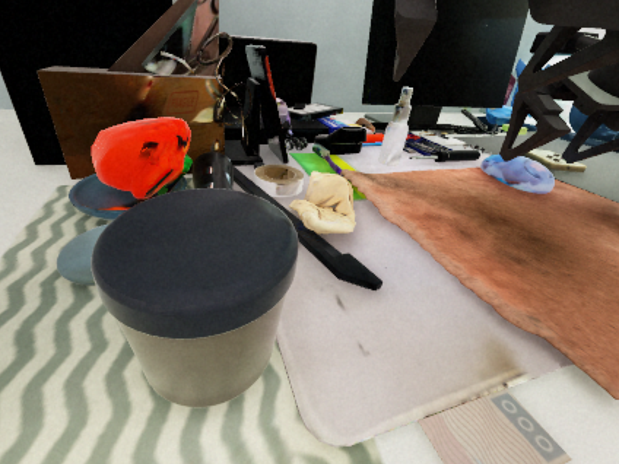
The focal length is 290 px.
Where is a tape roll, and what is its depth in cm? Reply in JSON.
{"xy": [288, 181], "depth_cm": 30.8}
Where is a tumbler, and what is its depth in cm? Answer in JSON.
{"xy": [167, 369], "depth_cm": 11.0}
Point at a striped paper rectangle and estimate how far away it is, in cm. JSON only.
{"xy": [497, 447], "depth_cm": 12.5}
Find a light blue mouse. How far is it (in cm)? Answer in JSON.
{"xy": [530, 180], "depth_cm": 35.4}
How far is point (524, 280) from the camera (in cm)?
21.0
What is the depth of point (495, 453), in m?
0.123
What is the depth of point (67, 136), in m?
0.293
